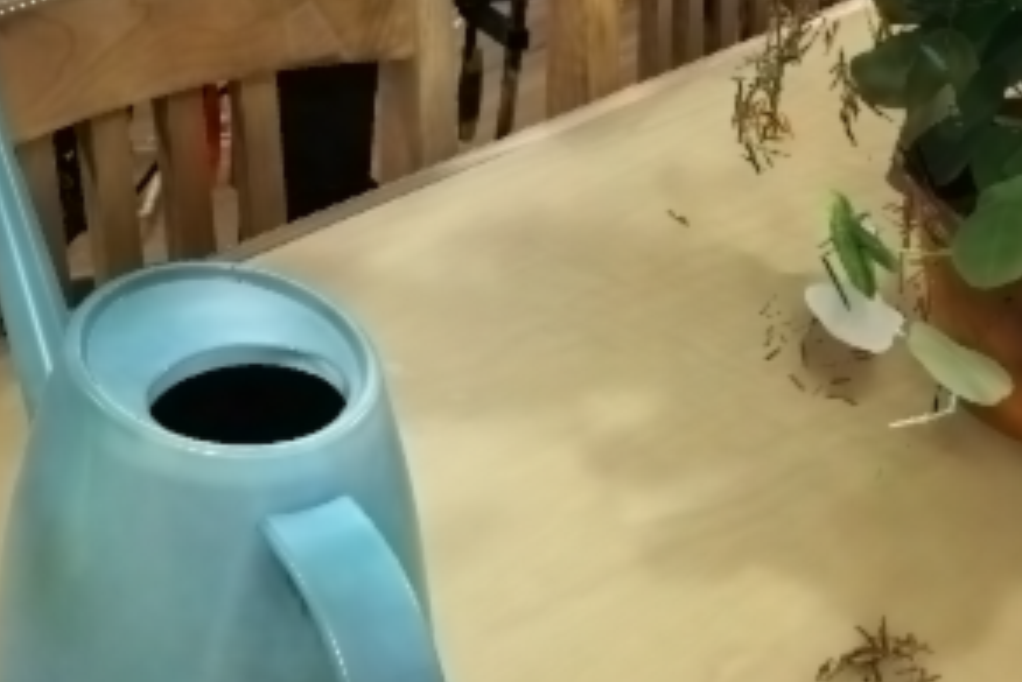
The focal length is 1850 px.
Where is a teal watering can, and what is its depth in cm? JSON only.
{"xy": [176, 421], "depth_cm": 54.8}
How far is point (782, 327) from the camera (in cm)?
86.0
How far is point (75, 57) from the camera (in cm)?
84.7
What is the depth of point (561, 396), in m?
0.79
